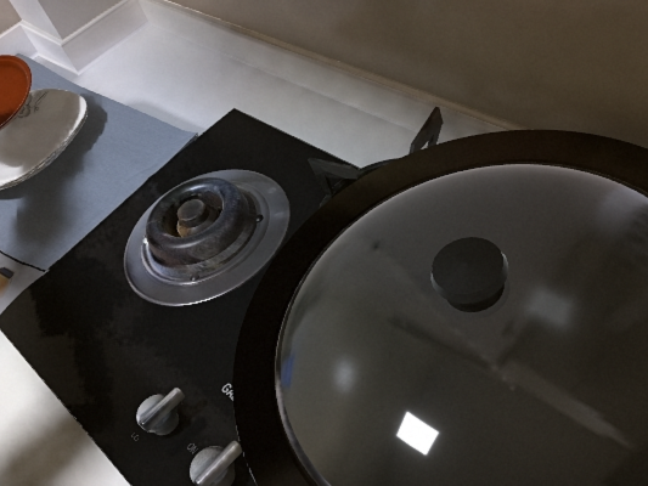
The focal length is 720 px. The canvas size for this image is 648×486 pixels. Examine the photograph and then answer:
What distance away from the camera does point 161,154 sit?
0.971 meters

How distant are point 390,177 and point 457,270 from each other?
17.8 centimetres

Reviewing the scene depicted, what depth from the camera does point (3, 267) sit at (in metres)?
0.913

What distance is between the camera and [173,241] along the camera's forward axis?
0.786 meters

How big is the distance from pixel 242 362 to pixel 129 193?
483mm

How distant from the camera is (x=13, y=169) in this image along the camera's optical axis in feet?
3.379

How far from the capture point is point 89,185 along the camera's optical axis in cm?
97.5

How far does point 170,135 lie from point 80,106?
0.526 ft

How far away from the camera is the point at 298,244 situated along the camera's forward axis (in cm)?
57.1

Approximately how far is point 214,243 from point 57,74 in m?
0.601

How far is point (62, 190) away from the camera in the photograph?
98.4 cm

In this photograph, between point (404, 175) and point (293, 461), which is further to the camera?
point (404, 175)

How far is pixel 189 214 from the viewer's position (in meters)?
0.806

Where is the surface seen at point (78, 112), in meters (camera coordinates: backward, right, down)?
(-1.051, -0.357, -0.190)

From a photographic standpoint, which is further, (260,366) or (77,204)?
(77,204)

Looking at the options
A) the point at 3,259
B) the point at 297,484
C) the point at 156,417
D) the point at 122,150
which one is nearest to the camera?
the point at 297,484

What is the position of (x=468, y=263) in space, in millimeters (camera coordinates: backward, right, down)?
(-425, 86, 12)
